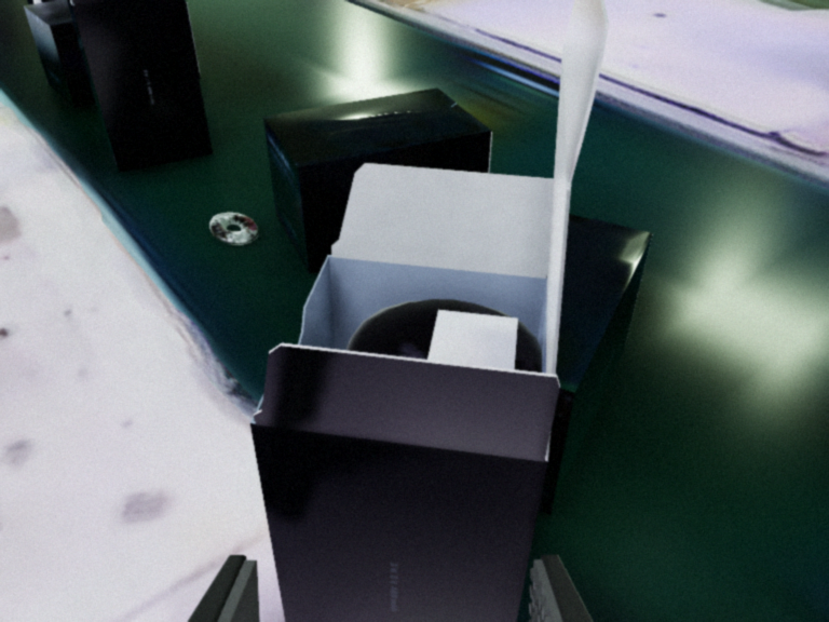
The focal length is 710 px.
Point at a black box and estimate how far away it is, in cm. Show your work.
Location: (132, 108)
Edge pixels: (90, 87), (196, 66)
Size in the image = √((196 - 90)² + (87 - 66)²) = 108 px
True size ≈ 7.1 cm
Distance from the camera = focal length · true size / size in the image = 710 · 7.1 / 108 = 46.7 cm
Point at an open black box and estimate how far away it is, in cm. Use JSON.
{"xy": [419, 442], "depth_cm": 15.7}
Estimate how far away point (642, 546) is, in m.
0.27
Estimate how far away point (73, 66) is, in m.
0.58
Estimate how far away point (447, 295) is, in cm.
22.1
